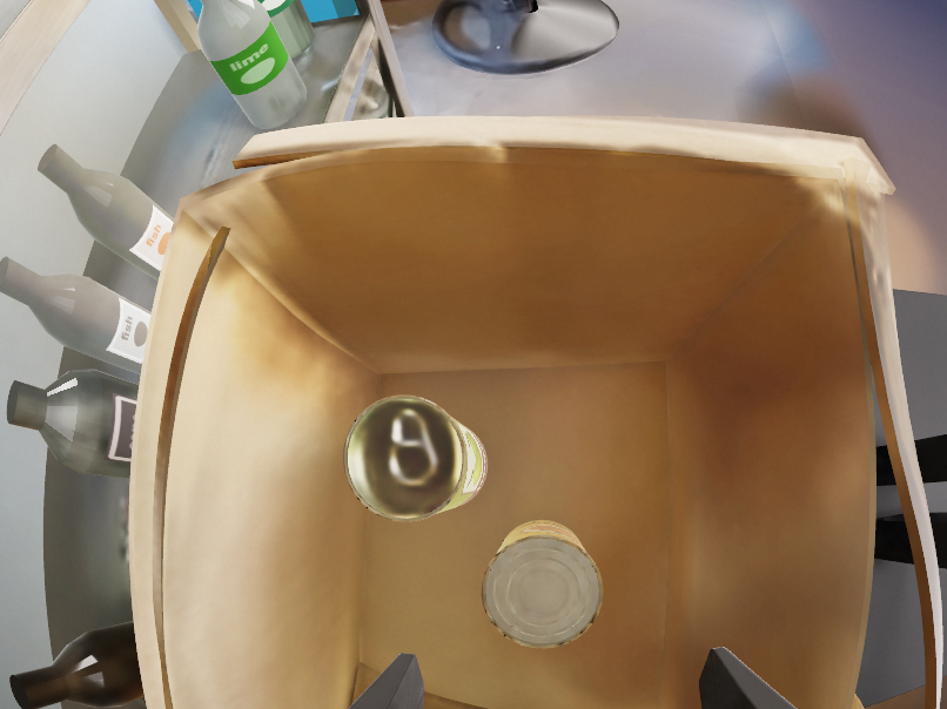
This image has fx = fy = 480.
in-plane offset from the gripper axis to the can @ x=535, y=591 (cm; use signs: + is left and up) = (+0.8, -7.2)
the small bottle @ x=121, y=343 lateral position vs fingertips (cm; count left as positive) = +34.2
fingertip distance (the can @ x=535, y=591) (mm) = 122
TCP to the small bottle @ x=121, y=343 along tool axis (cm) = 21.2
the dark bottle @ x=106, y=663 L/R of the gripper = left
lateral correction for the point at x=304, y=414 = left
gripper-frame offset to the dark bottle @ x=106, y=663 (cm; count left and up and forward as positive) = (+28.8, -15.9, +4.5)
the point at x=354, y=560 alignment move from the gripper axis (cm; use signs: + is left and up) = (+12.1, -11.3)
